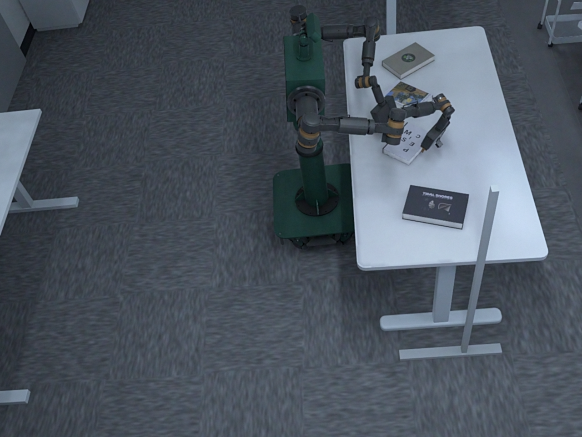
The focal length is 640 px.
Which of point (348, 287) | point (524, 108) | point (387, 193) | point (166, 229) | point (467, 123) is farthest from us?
point (524, 108)

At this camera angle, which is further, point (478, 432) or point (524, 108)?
point (524, 108)

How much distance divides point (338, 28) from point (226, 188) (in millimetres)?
1367

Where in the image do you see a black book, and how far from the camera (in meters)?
(455, 209), 2.816 meters

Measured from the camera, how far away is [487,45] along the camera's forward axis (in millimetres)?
3536

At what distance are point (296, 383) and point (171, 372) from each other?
2.178ft

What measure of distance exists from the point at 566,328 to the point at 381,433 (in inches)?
42.73

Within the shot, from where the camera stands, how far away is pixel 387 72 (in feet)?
11.489

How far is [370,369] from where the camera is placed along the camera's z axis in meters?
3.209

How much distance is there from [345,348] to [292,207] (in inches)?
32.73

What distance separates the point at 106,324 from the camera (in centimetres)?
356.7

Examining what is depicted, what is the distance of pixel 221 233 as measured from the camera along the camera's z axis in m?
3.864

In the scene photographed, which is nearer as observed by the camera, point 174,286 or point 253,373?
point 253,373

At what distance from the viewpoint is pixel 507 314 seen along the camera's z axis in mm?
3301

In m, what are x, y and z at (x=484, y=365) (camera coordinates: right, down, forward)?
(0.953, 0.725, 3.146)

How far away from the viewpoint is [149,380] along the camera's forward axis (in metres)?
3.323

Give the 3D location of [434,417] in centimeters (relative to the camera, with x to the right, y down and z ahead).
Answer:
(67.8, 94.1, 302.0)

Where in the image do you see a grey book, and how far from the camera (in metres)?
[398, 62], 3.485 metres

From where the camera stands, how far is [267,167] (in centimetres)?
415.2

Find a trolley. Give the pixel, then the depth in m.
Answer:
(553, 31), 4.389 m
